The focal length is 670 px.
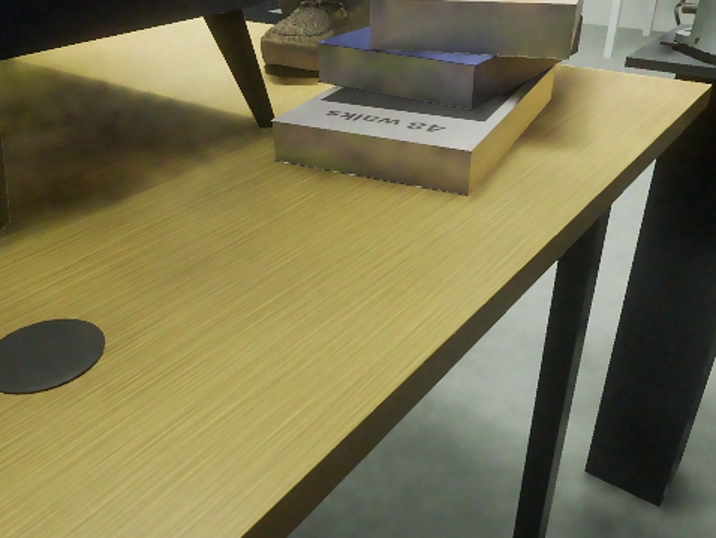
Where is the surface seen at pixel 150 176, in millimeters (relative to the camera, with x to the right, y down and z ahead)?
(-171, -76, 544)

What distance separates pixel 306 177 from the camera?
1.758 ft

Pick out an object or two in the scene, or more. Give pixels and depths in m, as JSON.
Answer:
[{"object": "white book", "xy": [418, 135], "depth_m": 0.511}, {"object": "blue book", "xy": [364, 74], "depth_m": 0.609}]

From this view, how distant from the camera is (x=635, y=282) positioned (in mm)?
1006

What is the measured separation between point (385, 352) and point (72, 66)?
72.3 cm

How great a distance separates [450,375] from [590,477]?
1.179 ft

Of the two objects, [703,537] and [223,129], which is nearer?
[223,129]

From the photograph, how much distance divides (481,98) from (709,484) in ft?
3.189

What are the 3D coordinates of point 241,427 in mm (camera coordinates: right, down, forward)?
(-52, 71, 295)

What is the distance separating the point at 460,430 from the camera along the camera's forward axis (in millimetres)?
1318

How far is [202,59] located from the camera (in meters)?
0.886

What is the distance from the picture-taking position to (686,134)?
0.877m

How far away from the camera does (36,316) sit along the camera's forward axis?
371 millimetres

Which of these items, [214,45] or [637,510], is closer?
[214,45]

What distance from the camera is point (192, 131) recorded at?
2.092 feet

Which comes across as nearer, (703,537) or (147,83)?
(147,83)

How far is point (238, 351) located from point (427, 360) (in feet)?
0.317

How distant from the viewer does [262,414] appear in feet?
0.991
